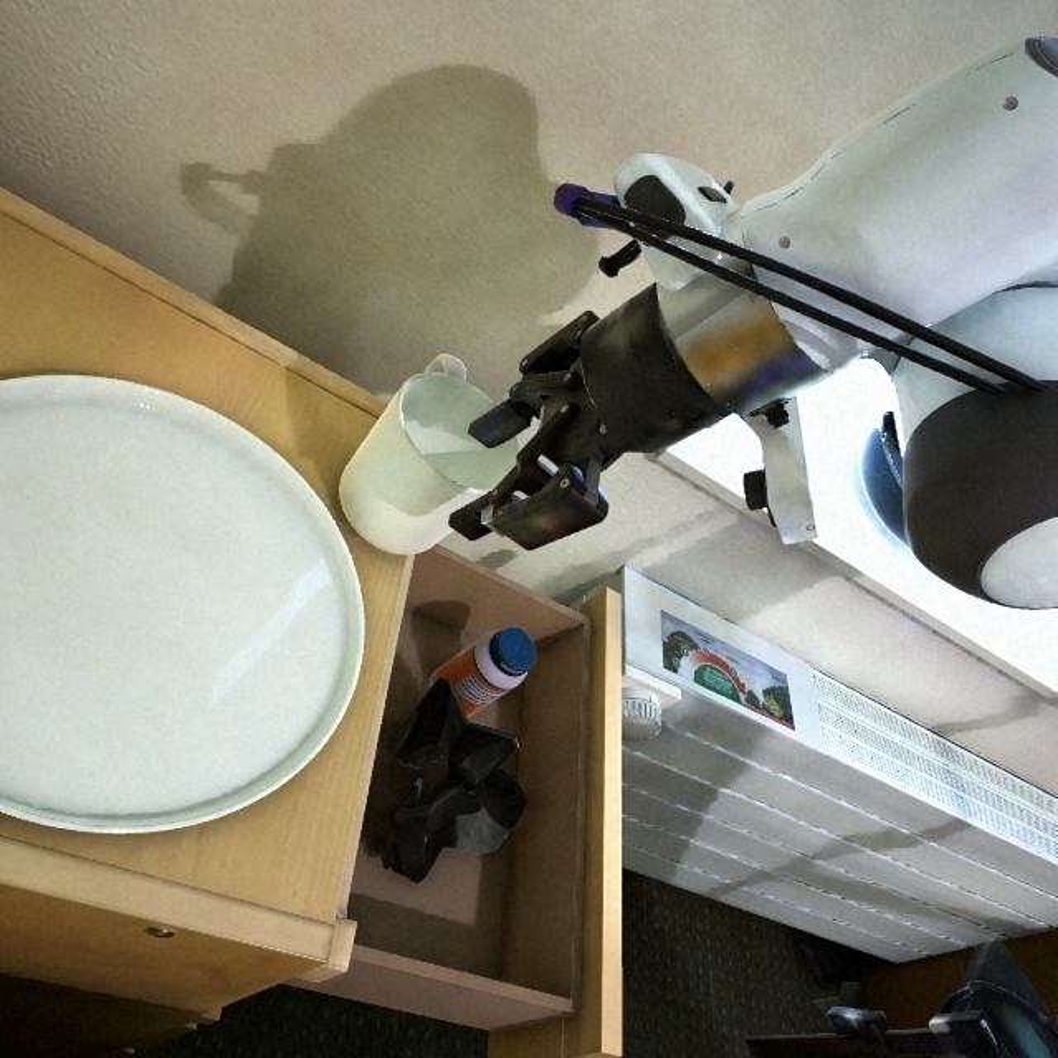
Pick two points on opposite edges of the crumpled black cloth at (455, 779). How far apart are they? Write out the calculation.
Real size ~ 13.6 cm
Opposite edges: (386, 869), (494, 729)
Size in the image = sqrt((494 - 386)**2 + (869 - 729)**2) = 177 px
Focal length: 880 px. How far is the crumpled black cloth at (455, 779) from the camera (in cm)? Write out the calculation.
Distance = focal length * real size / size in the image = 880 * 13.6 / 177 = 67.6 cm
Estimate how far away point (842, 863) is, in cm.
125.3
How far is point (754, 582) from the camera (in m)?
0.983
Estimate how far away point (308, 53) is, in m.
0.587
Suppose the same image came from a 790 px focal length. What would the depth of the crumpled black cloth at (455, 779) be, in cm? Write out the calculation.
Distance = focal length * real size / size in the image = 790 * 13.6 / 177 = 60.7 cm
